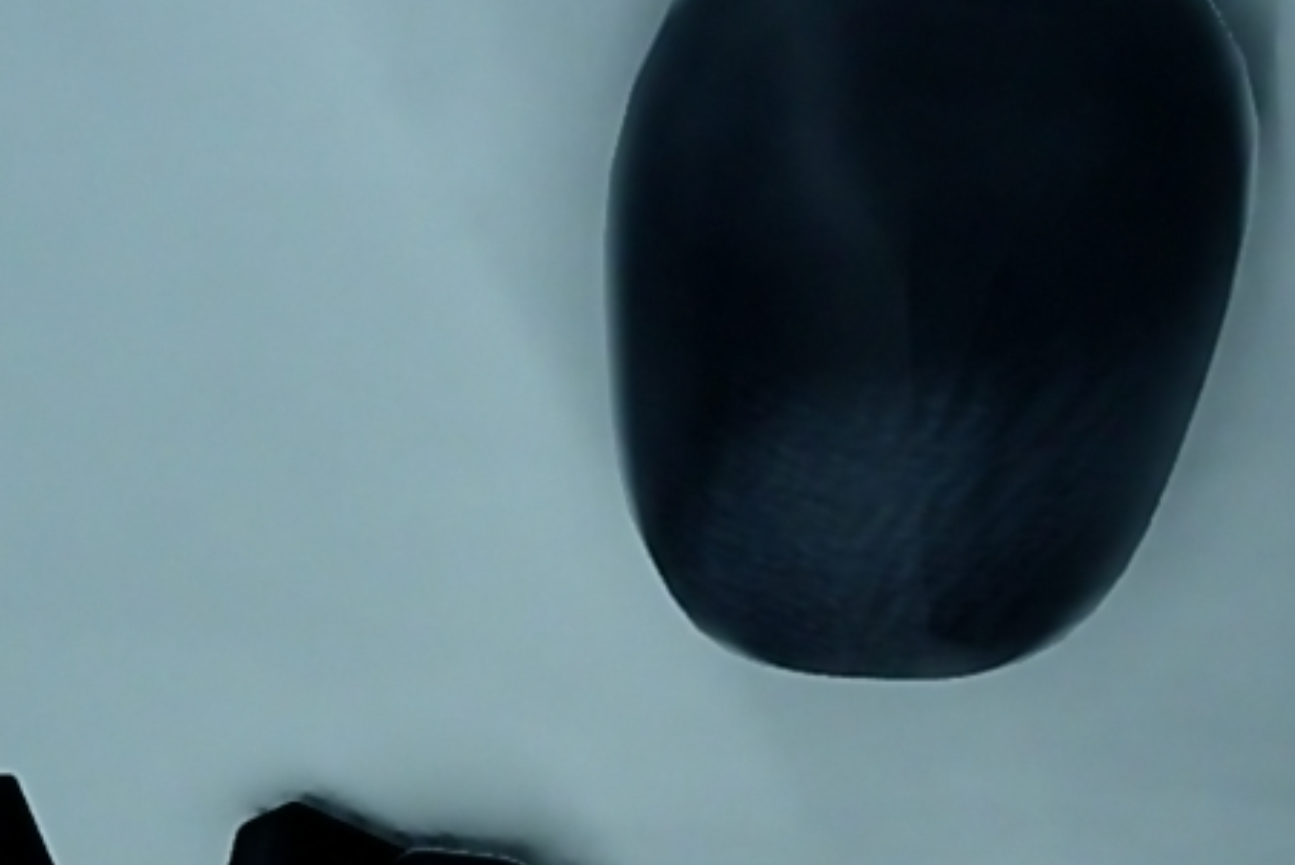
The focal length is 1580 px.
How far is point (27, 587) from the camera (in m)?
0.206
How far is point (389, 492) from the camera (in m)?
0.191
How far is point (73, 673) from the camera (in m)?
0.222
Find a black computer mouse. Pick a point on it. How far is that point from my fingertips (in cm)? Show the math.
Where the fingertips would meet: pixel (675, 826), depth ~ 11.2 cm
Black computer mouse: pixel (966, 214), depth ~ 12.4 cm
Ahead = object depth - fingertip depth = 12.4 - 11.2 = 1.2 cm
Right of the fingertips ~ 2.2 cm
Down from the fingertips ~ -4.4 cm
Total distance = sqrt(ahead**2 + right**2 + down**2) = sqrt(1.2**2 + 2.2**2 + (-4.4)**2) = 5.1 cm
